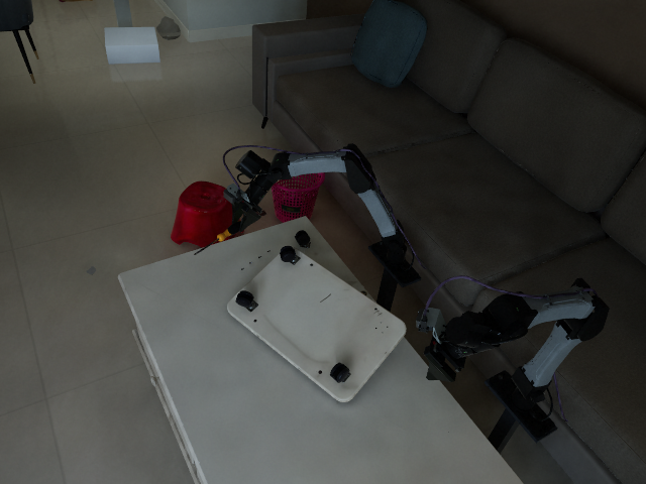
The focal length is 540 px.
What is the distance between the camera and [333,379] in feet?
4.890

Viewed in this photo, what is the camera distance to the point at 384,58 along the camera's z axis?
272.5cm

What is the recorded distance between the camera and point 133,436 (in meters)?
1.811

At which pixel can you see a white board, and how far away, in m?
(333,324), 1.590 m

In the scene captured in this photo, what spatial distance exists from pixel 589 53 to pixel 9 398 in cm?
260.7

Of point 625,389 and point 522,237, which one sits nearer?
point 625,389

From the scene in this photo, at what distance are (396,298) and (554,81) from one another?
1102 millimetres

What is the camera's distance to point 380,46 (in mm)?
2733

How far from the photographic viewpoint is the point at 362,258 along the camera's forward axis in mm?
2515

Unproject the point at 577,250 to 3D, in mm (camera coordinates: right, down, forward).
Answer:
(965, 32, 2013)

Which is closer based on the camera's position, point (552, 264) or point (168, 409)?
point (168, 409)

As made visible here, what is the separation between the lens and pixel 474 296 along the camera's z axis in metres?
1.899

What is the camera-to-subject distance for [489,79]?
240.0cm

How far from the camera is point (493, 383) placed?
1533 millimetres

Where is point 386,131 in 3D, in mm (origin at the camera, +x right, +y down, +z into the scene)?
(294, -515, 2512)

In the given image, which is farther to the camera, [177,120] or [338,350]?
[177,120]

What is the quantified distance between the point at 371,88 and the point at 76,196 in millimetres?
1564

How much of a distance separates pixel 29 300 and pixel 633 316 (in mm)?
2233
